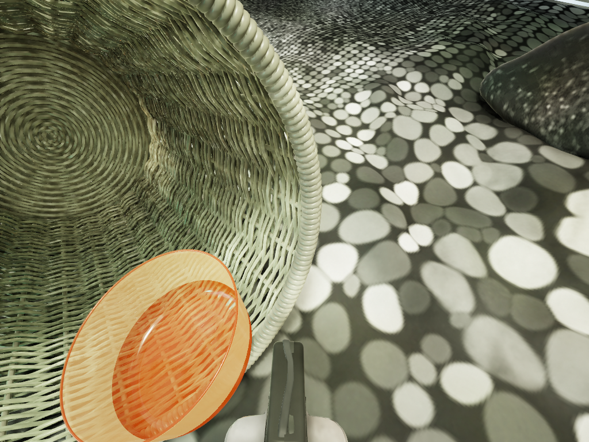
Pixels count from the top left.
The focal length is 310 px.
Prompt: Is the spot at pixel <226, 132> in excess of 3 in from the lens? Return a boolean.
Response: True

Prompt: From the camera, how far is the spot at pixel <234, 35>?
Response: Roughly 4.6 in

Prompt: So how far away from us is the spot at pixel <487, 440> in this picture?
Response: Roughly 8.1 in

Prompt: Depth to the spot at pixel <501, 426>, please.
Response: Roughly 8.4 in

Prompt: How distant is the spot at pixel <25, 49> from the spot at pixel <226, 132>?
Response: Roughly 8.6 in

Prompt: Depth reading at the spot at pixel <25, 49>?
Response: Roughly 10.7 in

